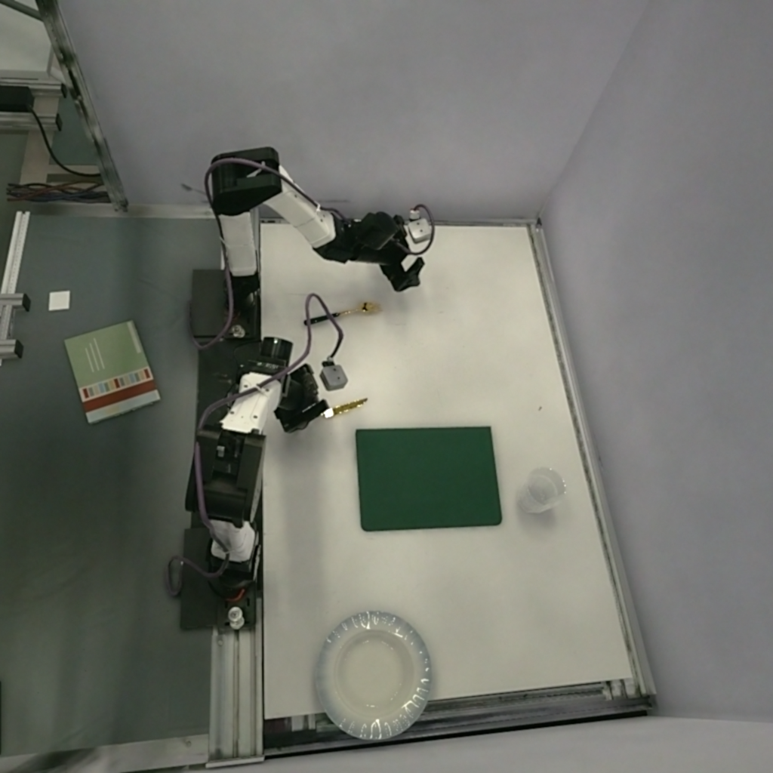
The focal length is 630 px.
From where the picture was taken, the clear cup located at (547, 493) is about 4.4 ft away.
The white plate located at (386, 672) is roughly 0.7 ft across.
A straight line from the dark green placemat located at (395, 486) to the white plate located at (386, 672) would be 1.2 ft long.
In the depth comparison of the white plate located at (386, 672) and the colorful booklet located at (116, 351), the closer one is the white plate.
The width of the dark green placemat located at (395, 486) is about 1.0 ft.
A gripper closing on the clear cup located at (547, 493) needs an opening of about 0.3 ft.
